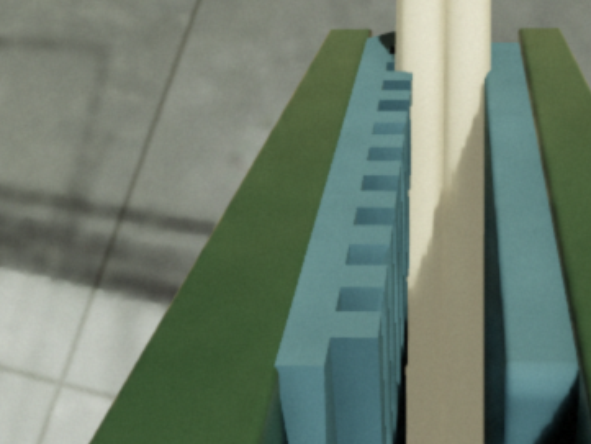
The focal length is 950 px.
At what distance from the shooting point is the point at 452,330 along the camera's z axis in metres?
0.065

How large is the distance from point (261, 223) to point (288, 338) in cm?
1.0

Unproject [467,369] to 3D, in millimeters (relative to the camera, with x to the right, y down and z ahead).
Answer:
(12, 10, 64)

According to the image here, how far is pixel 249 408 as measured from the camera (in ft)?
0.118

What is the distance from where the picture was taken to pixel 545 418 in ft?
0.125

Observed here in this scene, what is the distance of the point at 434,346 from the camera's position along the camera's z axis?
6.5 centimetres

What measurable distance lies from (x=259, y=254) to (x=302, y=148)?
1.3cm

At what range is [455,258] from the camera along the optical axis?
0.216 ft

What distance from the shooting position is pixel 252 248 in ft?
0.154

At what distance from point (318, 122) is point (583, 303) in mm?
26

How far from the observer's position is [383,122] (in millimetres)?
61

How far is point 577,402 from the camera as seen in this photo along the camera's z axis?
3.7 cm

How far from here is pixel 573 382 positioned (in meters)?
0.037

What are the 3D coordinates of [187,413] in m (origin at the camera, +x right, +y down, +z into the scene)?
(-0.004, 0.007, 0.036)

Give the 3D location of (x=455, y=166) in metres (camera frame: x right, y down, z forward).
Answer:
(0.011, -0.004, 0.067)
